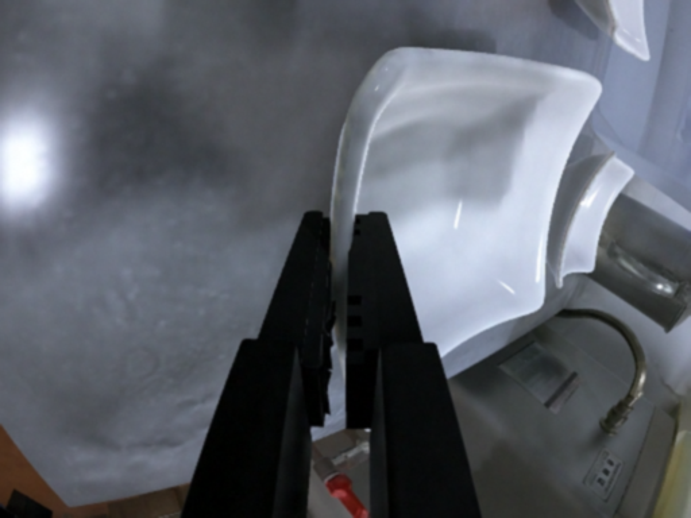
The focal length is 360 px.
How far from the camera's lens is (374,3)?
0.081m

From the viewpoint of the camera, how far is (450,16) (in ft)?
0.316

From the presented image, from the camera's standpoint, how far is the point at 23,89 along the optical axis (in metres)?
0.046

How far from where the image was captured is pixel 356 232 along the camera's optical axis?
6.4 cm

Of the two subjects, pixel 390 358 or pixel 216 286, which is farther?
pixel 216 286

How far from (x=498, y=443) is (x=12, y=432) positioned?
0.337 m

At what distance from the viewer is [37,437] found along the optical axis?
0.266ft

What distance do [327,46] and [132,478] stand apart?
0.182 meters

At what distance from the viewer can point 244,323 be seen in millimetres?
113

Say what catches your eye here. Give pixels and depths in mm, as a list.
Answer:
- curved hose (607, 319): 338 mm

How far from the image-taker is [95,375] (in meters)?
0.088

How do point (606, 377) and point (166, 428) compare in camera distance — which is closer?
point (166, 428)

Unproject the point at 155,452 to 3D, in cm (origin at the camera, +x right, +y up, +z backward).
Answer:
(-7.9, -8.1, -11.8)

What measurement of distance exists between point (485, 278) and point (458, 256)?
1.2 cm

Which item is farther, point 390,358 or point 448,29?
point 448,29

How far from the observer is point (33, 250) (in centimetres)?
6.3

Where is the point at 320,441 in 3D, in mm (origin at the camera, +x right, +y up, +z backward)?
(-42, -305, -539)

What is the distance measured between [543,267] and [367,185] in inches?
2.72
